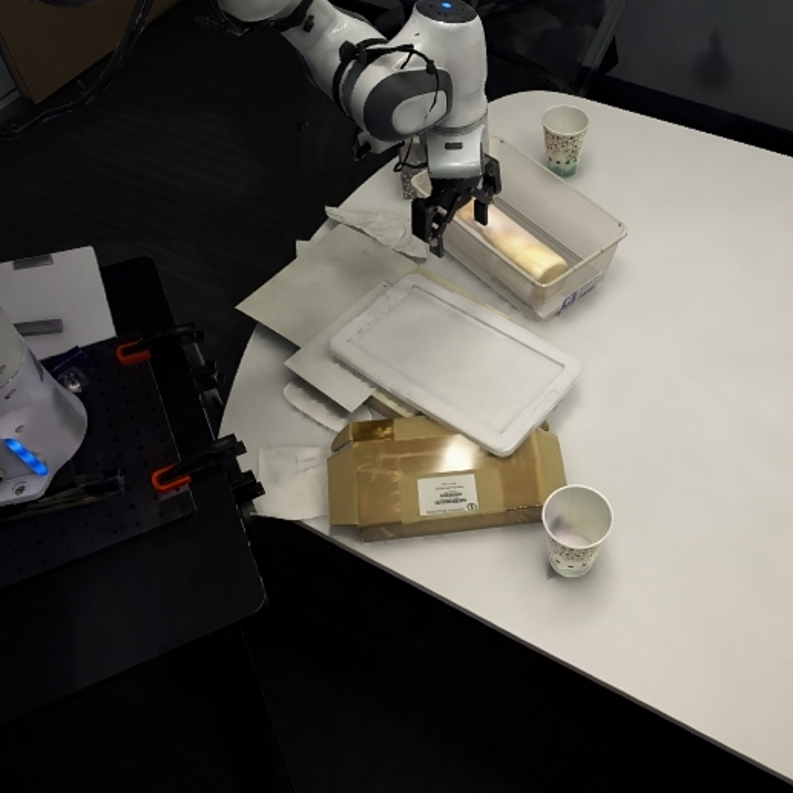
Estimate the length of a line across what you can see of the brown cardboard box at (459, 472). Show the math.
Real span ≈ 31.5 cm
Opposite edges: (328, 485), (562, 463)
Span in the image = sqrt((562 - 328)^2 + (485 - 463)^2) = 235 px
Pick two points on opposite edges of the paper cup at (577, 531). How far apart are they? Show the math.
Real span ≈ 8.3 cm
Opposite edges: (543, 512), (601, 545)
Span in the image = sqrt((601 - 543)^2 + (545 - 512)^2) = 67 px
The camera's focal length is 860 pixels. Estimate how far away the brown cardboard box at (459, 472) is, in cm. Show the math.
Depth = focal length * real span / span in the image = 860 * 31.5 / 235 = 115.3 cm
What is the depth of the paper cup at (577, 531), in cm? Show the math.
Depth = focal length * real span / span in the image = 860 * 8.3 / 67 = 106.5 cm
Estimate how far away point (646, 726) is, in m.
1.699
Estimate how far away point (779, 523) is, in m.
1.184
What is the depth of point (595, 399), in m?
1.306
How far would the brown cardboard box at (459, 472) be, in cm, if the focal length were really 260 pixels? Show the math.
Depth = focal length * real span / span in the image = 260 * 31.5 / 235 = 34.9 cm
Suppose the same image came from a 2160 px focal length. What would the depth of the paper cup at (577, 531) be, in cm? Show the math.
Depth = focal length * real span / span in the image = 2160 * 8.3 / 67 = 267.6 cm
